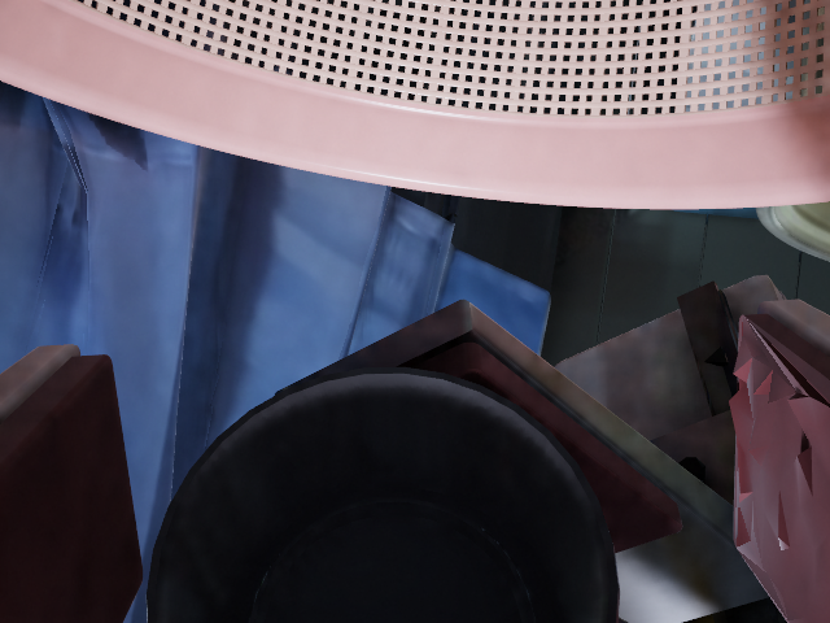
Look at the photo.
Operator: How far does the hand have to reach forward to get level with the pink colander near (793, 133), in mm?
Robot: The pink colander near (793, 133): 296 mm.
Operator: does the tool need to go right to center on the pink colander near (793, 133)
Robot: Yes
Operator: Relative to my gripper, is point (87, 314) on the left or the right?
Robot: Left, that's it.
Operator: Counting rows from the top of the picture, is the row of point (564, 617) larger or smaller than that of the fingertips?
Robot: The row number is larger for point (564, 617).
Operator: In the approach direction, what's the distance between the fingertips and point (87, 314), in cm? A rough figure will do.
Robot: 31 cm.
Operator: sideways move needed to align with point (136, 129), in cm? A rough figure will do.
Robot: It's 12 cm left.
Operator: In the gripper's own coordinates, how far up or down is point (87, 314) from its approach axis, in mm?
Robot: Go 71 mm down.
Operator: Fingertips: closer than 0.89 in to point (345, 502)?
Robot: Yes
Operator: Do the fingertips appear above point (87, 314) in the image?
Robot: No.
